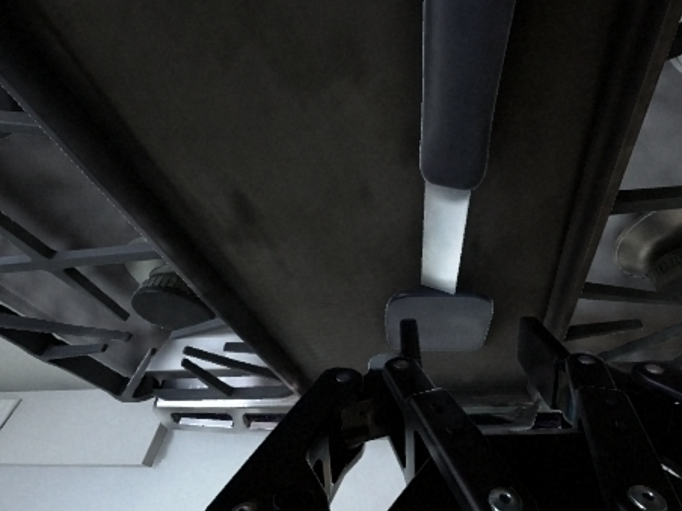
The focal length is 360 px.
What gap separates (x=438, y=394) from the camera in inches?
3.68

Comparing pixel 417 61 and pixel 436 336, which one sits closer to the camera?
pixel 417 61

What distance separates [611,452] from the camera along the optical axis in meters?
0.068

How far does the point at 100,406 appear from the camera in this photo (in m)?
0.605

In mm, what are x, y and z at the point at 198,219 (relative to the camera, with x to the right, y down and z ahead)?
(-72, -19, 207)

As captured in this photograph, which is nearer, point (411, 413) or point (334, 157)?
point (411, 413)

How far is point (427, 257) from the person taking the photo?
0.176m

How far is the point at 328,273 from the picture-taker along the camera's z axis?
226 mm

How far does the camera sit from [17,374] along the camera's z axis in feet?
2.005

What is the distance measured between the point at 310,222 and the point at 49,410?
647mm

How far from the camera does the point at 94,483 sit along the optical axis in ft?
1.791

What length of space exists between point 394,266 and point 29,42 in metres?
0.175

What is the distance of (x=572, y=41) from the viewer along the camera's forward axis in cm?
11.2

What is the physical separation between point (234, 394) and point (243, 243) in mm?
301

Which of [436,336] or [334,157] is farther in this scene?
[436,336]

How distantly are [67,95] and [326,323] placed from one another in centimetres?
18.5

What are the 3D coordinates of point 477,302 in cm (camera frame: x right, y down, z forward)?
(7.7, 2.6, 19.3)
